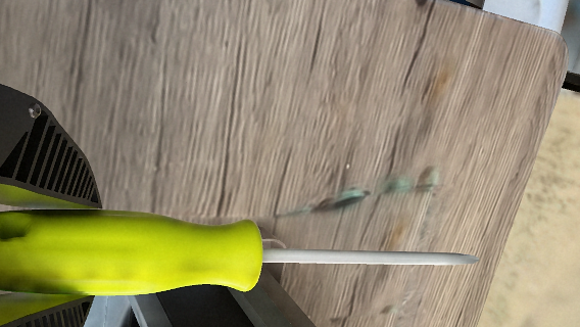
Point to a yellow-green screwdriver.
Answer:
[123,246]

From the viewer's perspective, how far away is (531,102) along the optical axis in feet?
1.493

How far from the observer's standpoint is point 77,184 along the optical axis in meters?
0.162

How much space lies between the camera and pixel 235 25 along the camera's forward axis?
12.47 inches

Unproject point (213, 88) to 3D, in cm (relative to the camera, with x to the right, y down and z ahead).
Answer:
(-4.4, -4.4, 32.3)

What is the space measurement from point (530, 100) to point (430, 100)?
10.6cm

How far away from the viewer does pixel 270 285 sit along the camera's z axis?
0.336 meters

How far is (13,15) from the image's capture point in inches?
10.38

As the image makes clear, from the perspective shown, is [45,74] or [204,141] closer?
[45,74]

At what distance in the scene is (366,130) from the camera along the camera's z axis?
38.5 centimetres

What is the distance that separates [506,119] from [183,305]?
0.295 meters

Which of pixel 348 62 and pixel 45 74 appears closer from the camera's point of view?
pixel 45 74

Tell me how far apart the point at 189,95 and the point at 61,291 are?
0.563 feet

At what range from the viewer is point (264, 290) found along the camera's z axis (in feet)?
1.081

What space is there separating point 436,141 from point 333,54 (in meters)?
0.118

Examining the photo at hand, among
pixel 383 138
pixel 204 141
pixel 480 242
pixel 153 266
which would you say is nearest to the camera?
pixel 153 266

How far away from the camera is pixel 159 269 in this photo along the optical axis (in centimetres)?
17.0

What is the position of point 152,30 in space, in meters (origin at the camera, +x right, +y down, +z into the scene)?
(-0.073, -0.071, 0.296)
